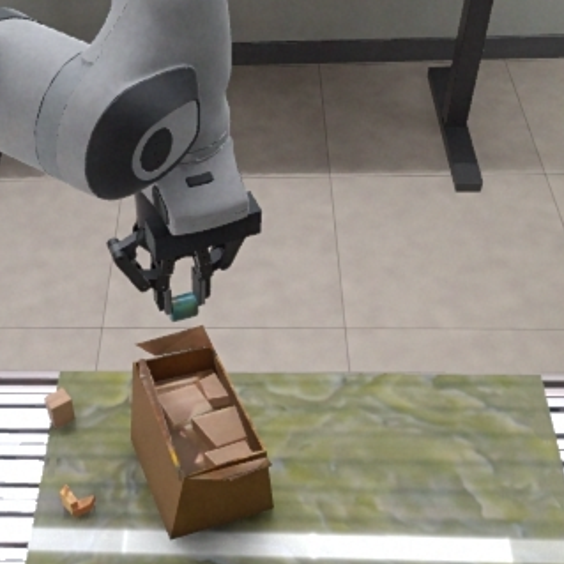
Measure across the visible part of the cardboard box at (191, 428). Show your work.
Real size: about 21.9 cm
Edge pixels: (156, 338), (228, 521)
Size in the image = sqrt((228 - 156)^2 + (521 - 338)^2) = 197 px
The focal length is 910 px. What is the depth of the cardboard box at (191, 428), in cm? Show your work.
Distance from the camera = focal length * real size / size in the image = 910 * 21.9 / 197 = 101.2 cm
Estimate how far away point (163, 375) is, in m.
1.047
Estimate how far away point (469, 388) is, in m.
1.140
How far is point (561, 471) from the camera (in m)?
1.050
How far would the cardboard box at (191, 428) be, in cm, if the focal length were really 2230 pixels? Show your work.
Distance from the camera = focal length * real size / size in the image = 2230 * 21.9 / 197 = 247.9 cm
